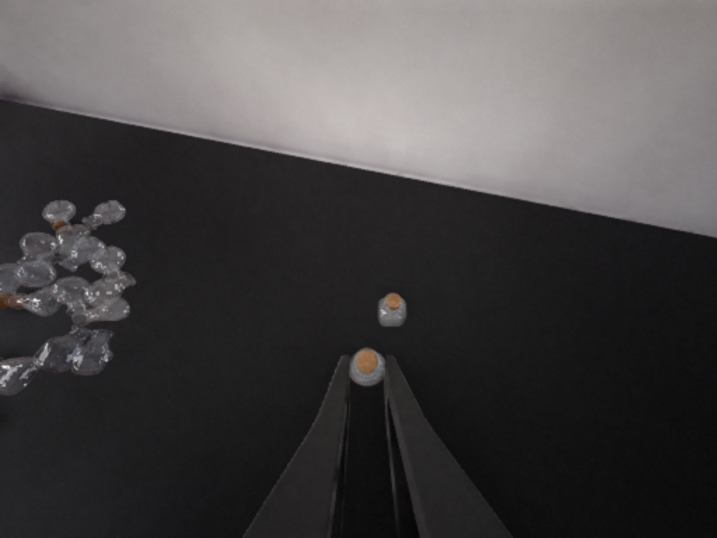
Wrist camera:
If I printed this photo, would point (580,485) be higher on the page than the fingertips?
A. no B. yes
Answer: A. no
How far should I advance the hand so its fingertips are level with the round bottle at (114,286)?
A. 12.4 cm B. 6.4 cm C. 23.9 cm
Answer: B. 6.4 cm
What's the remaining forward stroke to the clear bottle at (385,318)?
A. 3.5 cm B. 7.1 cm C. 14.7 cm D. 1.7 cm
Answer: A. 3.5 cm
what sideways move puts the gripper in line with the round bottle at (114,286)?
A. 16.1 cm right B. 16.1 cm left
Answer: B. 16.1 cm left
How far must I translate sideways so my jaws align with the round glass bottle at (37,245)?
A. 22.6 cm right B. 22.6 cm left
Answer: B. 22.6 cm left
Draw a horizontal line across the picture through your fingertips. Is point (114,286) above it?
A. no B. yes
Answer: B. yes
